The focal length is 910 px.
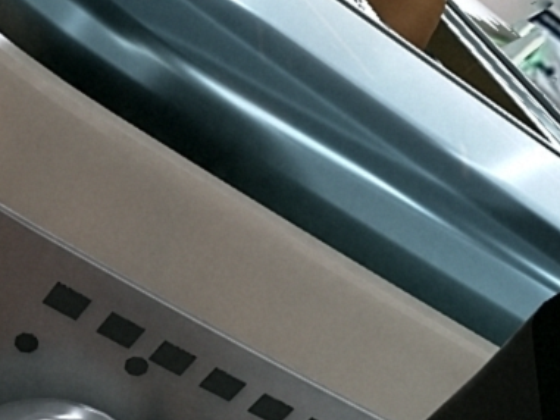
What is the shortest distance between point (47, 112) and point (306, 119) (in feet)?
0.079

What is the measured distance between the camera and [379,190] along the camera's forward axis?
91mm

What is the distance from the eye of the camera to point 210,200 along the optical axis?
8.6 centimetres

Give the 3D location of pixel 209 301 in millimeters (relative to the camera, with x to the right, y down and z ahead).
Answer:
(-7, 9, 91)

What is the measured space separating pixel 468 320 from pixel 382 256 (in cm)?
1.3

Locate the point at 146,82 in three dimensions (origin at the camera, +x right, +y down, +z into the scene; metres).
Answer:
(-0.012, -0.011, 0.081)

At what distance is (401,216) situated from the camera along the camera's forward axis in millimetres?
93

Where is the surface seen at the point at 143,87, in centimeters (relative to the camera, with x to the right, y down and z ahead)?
(-1.2, -1.1, 8.1)

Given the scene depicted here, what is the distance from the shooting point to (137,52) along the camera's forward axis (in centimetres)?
8.0

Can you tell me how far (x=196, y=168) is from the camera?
85 mm

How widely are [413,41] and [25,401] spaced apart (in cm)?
10.9

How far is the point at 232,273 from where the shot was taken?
90 millimetres

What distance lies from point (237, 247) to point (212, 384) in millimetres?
17

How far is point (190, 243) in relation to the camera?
87mm

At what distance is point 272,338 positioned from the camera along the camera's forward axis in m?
0.095

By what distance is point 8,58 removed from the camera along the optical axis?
0.078m

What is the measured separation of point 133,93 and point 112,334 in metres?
0.025
